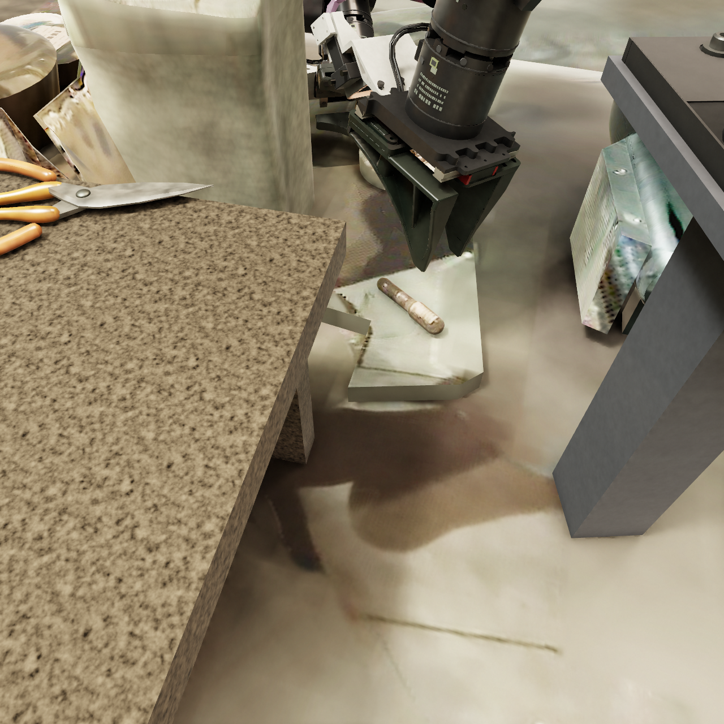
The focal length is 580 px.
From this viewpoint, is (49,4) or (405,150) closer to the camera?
(405,150)

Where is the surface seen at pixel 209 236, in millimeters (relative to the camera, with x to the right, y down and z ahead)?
(-85, -70, 322)

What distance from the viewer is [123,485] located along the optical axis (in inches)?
8.83

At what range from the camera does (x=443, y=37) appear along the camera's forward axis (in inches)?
13.75

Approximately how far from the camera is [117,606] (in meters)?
0.196

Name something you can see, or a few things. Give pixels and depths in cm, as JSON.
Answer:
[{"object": "metal rod", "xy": [418, 307], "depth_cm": 51.0}, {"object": "orange handled scissors", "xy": [135, 195], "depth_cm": 33.2}]

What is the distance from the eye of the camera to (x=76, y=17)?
368mm

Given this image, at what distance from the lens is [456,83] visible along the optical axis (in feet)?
1.189

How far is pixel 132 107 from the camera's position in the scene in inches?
16.64

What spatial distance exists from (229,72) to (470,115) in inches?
6.50

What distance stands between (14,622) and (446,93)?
35.5 cm

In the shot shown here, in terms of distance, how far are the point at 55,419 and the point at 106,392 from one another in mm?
23

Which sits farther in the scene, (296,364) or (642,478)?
(642,478)

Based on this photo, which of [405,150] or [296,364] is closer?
[296,364]

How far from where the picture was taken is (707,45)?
26.9 cm

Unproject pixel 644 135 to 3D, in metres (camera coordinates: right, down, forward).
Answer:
(0.126, -0.101, 0.258)

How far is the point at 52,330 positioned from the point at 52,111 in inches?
13.51

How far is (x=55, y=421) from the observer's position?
24.3 centimetres
